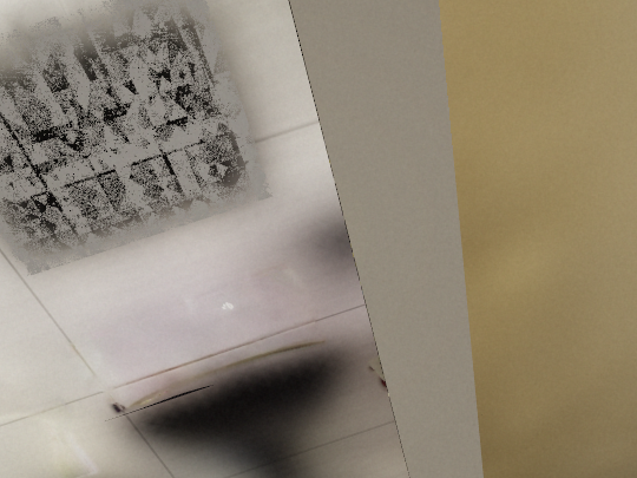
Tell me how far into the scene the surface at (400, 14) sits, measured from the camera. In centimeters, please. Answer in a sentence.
The range from the camera to the surface at (400, 14) is 41.0 cm.
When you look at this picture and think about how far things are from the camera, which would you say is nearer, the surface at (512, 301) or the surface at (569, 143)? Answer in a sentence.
Of the surface at (512, 301) and the surface at (569, 143), the one in front from the camera's view is the surface at (569, 143).
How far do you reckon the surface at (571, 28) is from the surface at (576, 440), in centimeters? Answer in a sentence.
The actual distance between the surface at (571, 28) and the surface at (576, 440) is close to 88.4 cm.
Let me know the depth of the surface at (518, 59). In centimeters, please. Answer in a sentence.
From where the picture was taken, the surface at (518, 59) is about 46.0 cm away.
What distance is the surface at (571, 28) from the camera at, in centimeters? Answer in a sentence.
From the lens, the surface at (571, 28) is about 45.7 cm away.
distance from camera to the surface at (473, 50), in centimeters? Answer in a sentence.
The depth of the surface at (473, 50) is 44.4 cm.
